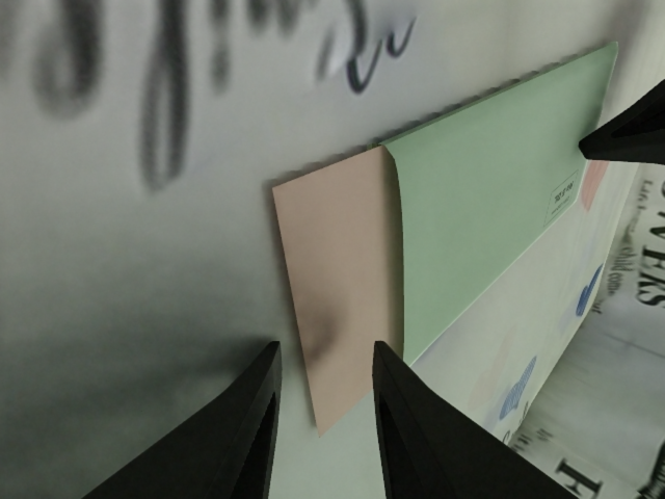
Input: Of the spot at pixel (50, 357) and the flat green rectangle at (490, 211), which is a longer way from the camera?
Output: The flat green rectangle at (490, 211)
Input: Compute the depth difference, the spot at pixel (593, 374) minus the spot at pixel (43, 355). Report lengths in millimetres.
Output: 446 mm
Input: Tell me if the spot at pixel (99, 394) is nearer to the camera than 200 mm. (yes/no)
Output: Yes
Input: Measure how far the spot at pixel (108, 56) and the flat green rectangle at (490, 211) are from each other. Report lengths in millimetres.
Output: 156 mm
